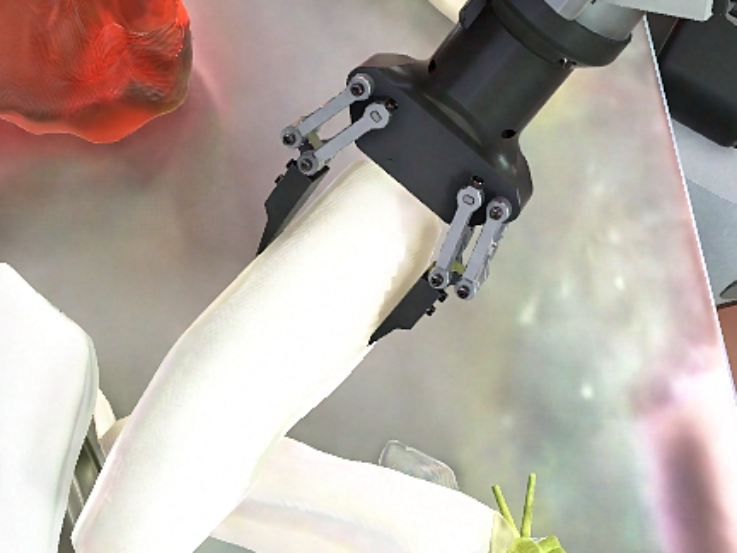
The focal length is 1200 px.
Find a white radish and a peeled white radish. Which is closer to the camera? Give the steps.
White radish: pixel (388, 540), depth ≈ 65.7 cm
Peeled white radish: pixel (365, 221), depth ≈ 54.4 cm
Depths: 54.4 < 65.7
Answer: peeled white radish
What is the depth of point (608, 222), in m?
0.800
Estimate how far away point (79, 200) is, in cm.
75.8
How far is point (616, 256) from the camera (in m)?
0.796
